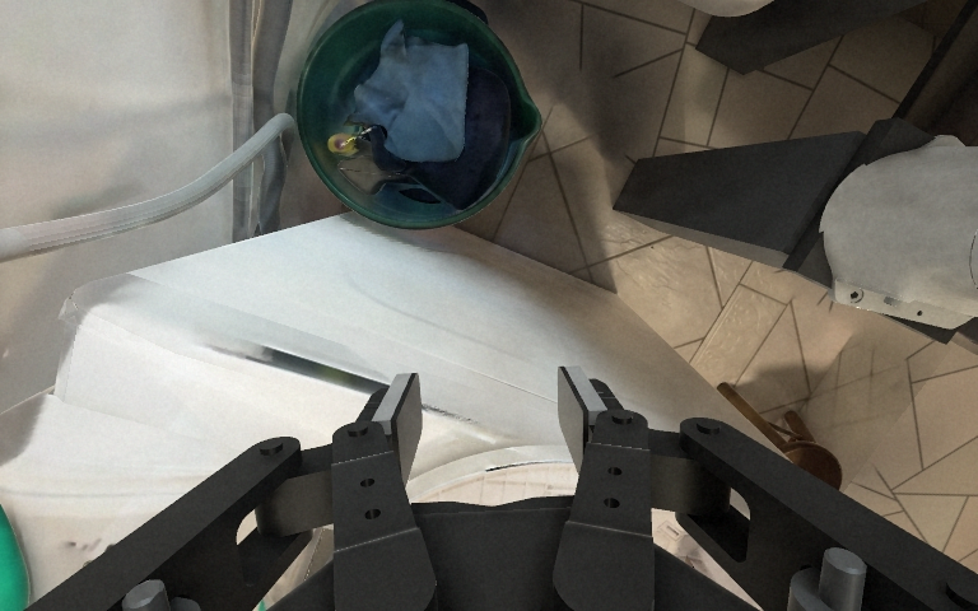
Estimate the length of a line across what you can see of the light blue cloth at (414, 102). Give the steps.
Physical span ≈ 18.4 cm
Edges: (394, 155), (438, 43)
Apparent span = sqrt((438 - 394)^2 + (155 - 43)^2) = 120 px
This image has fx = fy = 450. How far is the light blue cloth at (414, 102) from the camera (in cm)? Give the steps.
Distance from the camera = focal length * physical span / apparent span = 450 * 18.4 / 120 = 69.0 cm
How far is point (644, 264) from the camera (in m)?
1.240
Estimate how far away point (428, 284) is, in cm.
59.7
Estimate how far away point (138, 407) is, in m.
0.295
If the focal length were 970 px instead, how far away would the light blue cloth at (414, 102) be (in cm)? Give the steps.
Distance from the camera = focal length * physical span / apparent span = 970 * 18.4 / 120 = 148.7 cm
